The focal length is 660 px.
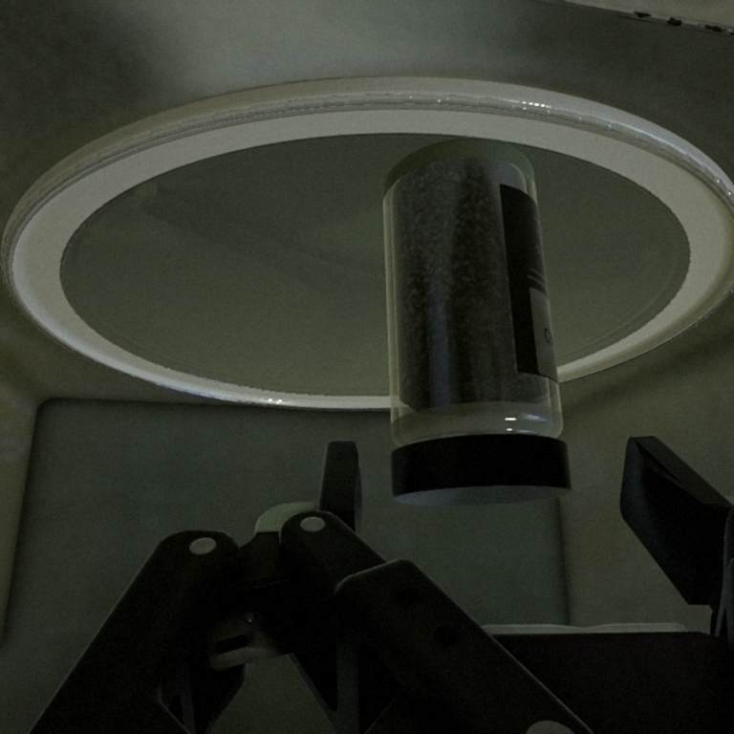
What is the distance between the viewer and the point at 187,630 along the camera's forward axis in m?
0.09

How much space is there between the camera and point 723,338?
0.32 meters

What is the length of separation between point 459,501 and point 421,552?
0.27 m

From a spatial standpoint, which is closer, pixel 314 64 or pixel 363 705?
pixel 363 705

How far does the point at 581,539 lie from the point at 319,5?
388mm

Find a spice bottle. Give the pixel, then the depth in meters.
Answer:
(452, 327), 0.157 meters

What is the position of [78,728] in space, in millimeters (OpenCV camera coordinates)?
(-32, 40, 73)

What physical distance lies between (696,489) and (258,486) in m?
0.33

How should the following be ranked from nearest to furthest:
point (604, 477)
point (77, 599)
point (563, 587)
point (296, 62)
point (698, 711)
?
1. point (698, 711)
2. point (296, 62)
3. point (77, 599)
4. point (604, 477)
5. point (563, 587)

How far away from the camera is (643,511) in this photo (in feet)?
0.48

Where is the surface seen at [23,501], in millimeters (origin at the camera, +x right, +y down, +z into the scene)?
(-205, 80, 392)

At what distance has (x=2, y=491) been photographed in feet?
1.16

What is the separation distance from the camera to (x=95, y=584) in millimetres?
388

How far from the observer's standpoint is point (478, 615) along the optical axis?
43.0 centimetres

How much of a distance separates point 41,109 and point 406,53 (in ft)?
0.28

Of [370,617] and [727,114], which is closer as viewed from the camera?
[370,617]

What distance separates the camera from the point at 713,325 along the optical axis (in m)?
0.31

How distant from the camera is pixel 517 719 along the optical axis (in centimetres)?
6.9
